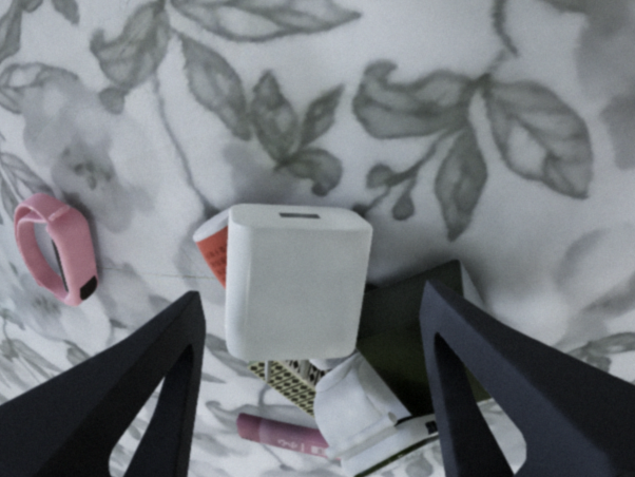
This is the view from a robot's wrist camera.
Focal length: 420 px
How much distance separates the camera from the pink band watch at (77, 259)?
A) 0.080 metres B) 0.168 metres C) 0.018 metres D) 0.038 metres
B

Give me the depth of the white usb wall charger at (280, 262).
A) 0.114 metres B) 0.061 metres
A

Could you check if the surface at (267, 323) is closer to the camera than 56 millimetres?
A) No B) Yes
A

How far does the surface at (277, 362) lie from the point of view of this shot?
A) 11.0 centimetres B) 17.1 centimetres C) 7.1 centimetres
B

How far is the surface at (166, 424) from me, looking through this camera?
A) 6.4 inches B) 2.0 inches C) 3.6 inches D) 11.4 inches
C

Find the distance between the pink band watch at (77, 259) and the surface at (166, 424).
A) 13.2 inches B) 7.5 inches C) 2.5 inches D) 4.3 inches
D

